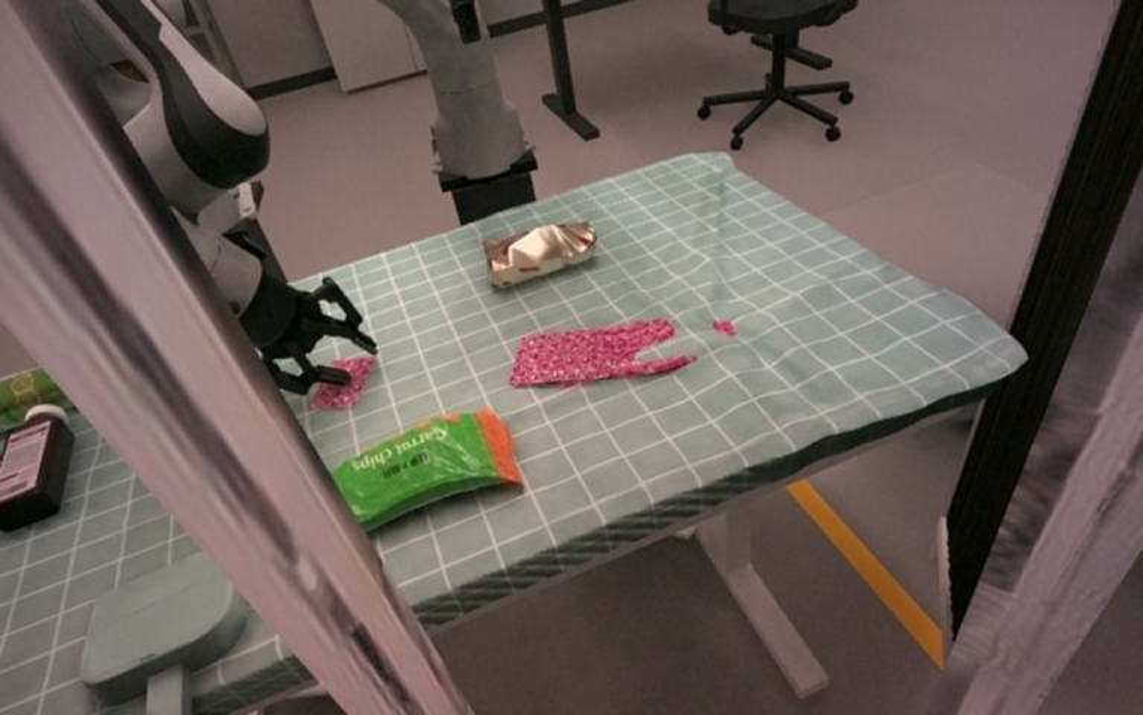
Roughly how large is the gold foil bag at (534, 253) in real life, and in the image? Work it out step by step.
Actual size: about 15.0 cm
Opposite edges: (486, 265), (596, 238)
Size in pixels = sqrt((596 - 486)^2 + (265 - 238)^2) = 113 px
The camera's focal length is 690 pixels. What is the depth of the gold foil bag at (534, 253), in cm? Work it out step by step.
Distance from the camera = focal length * actual size / size in pixels = 690 * 15.0 / 113 = 91.6 cm
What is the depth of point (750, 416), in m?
0.679
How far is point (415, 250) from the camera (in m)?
1.039
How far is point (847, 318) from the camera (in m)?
0.771
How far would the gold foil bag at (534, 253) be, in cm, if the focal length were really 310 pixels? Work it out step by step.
Distance from the camera = focal length * actual size / size in pixels = 310 * 15.0 / 113 = 41.2 cm
